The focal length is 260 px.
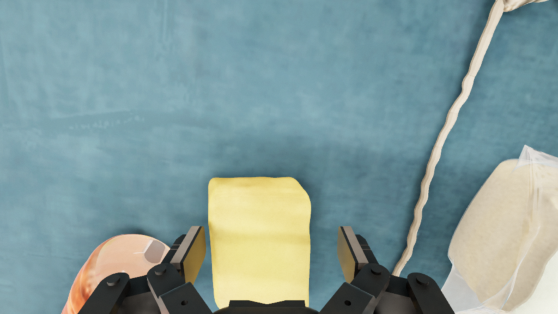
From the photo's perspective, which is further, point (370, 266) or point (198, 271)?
point (198, 271)

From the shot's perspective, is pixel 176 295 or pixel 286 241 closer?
pixel 176 295

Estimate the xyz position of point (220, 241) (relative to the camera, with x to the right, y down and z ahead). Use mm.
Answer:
(-38, 56, 174)

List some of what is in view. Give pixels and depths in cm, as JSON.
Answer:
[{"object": "beige cord", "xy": [430, 171], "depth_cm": 19.0}]

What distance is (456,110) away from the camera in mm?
176

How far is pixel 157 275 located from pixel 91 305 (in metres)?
0.025

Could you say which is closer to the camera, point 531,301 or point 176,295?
point 176,295

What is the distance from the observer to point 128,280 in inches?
4.62

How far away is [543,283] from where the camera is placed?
16.4cm

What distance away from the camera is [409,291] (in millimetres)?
115

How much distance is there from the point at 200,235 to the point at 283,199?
5.5cm

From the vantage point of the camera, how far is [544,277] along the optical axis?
163mm

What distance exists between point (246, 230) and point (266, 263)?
0.029 metres

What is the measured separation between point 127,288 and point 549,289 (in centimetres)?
24.3

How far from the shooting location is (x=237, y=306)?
10.6 cm

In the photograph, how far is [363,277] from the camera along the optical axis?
11.9 cm

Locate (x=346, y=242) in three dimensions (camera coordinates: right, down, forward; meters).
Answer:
(0.038, 0.047, 0.146)

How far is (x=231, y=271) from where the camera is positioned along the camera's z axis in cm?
18.1
